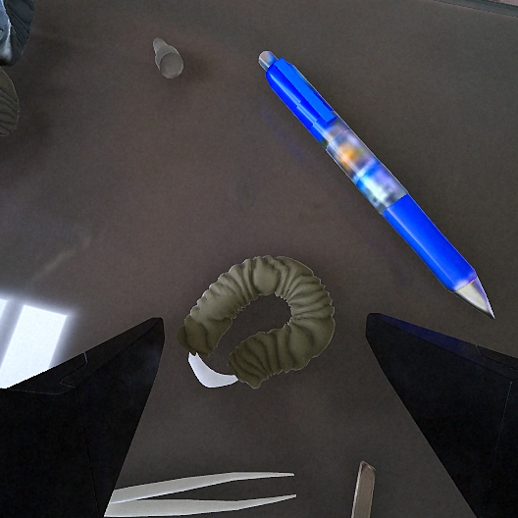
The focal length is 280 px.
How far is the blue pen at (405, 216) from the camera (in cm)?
12.1
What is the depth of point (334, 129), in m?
0.124
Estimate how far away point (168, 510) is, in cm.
9.9
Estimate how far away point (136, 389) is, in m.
0.083
